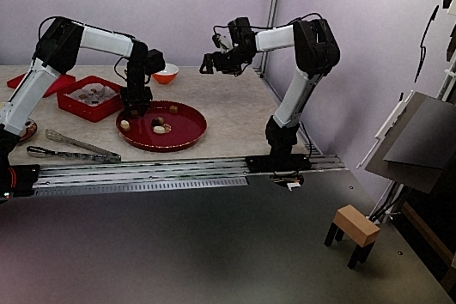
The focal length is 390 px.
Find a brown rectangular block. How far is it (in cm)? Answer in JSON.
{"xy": [361, 226], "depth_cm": 86.9}
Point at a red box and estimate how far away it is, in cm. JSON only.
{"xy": [63, 100], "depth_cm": 134.6}
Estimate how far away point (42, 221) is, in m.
0.940
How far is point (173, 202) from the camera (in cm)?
104.0
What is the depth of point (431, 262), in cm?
197.7
